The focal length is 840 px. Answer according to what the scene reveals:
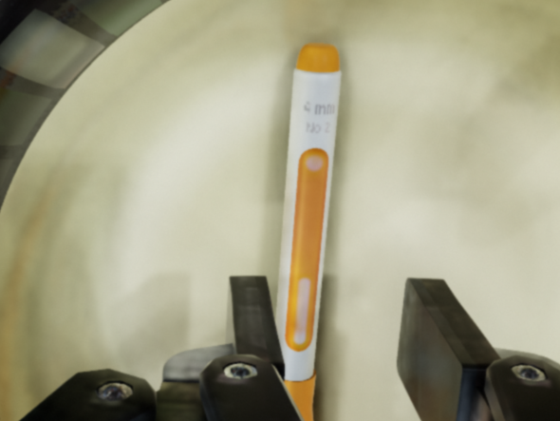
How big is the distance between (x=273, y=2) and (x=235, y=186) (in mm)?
43

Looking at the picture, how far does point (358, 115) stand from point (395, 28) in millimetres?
20

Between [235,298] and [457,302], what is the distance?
4.1 cm

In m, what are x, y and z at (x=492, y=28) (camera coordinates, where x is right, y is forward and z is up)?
(0.043, 0.179, 0.037)

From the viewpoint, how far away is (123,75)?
0.166 metres

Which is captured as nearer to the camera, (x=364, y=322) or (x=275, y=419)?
(x=275, y=419)

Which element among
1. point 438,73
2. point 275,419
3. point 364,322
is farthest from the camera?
point 364,322

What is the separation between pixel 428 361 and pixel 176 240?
0.222 ft

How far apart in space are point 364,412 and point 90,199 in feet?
0.293

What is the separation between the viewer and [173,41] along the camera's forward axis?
16.6 centimetres

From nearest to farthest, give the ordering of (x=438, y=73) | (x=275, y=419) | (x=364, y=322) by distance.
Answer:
(x=275, y=419) < (x=438, y=73) < (x=364, y=322)

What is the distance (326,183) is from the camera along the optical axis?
0.182m

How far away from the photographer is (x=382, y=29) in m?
0.179

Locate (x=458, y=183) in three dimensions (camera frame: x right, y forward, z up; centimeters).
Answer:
(4.1, 19.8, 0.6)

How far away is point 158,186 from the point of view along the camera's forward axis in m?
0.188

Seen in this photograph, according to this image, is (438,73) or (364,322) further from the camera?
(364,322)

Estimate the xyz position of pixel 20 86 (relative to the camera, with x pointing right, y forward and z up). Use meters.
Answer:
(-0.044, 0.142, 0.021)

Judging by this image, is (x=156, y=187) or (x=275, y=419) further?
(x=156, y=187)

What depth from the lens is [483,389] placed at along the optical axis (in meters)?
0.135

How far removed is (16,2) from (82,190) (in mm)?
59

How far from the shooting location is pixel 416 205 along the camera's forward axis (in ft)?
0.650

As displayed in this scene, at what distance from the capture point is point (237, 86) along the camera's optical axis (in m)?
0.181

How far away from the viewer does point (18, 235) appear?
0.564 ft
